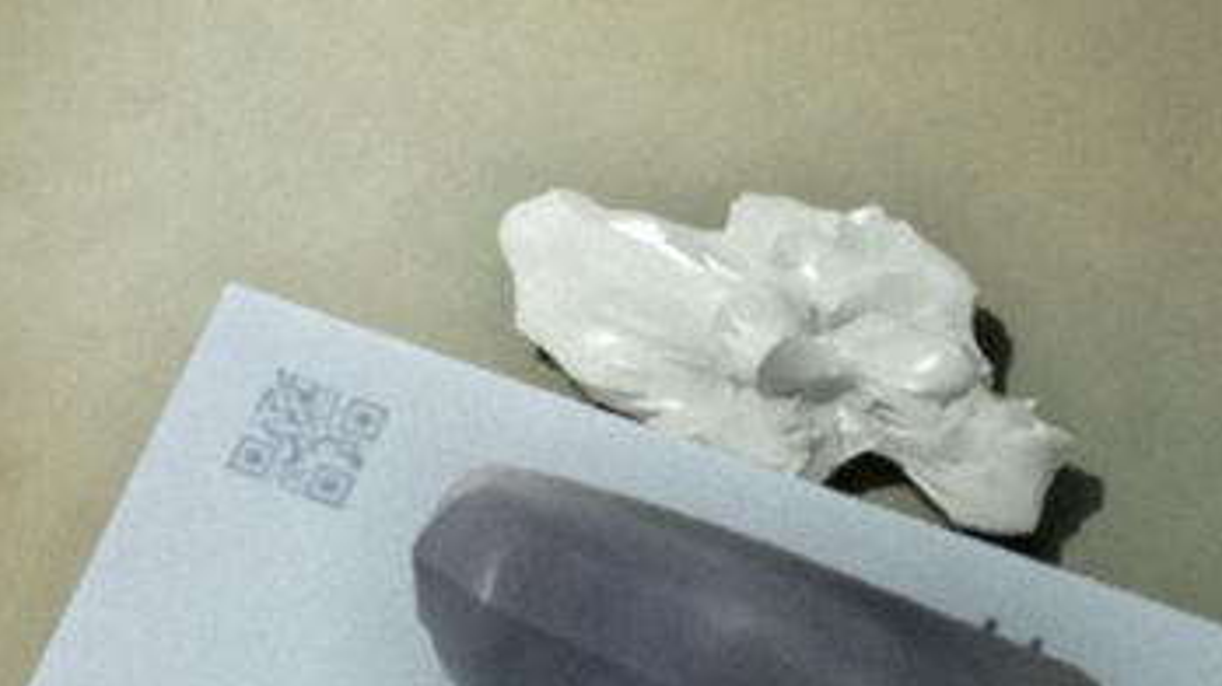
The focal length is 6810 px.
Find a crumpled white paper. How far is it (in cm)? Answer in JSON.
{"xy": [863, 309], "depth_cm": 62.9}
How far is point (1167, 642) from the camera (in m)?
0.592
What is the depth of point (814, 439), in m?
0.625
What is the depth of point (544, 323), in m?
0.632
